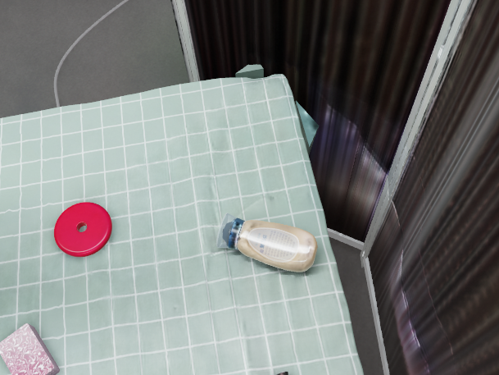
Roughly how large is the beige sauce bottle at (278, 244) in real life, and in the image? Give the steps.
True size ≈ 15.1 cm
Opposite edges: (218, 230), (315, 254)
Apparent size = sqrt((315 - 218)^2 + (254 - 230)^2) = 100 px
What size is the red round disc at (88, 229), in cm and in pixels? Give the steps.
True size ≈ 9.9 cm
Opposite edges: (54, 229), (112, 229)
Apparent size = 112 - 54 = 58 px
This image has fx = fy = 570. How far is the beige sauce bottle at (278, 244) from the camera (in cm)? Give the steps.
Depth = focal length * true size / apparent size = 570 * 15.1 / 100 = 86.1 cm
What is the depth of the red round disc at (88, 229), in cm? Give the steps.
Depth = focal length * true size / apparent size = 570 * 9.9 / 58 = 97.3 cm
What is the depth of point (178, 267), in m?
0.91
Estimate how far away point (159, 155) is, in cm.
100.5
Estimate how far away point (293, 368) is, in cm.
81.9
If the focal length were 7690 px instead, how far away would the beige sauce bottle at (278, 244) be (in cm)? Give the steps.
Depth = focal length * true size / apparent size = 7690 * 15.1 / 100 = 1161.2 cm
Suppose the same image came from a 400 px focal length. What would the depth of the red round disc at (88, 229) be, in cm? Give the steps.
Depth = focal length * true size / apparent size = 400 * 9.9 / 58 = 68.3 cm
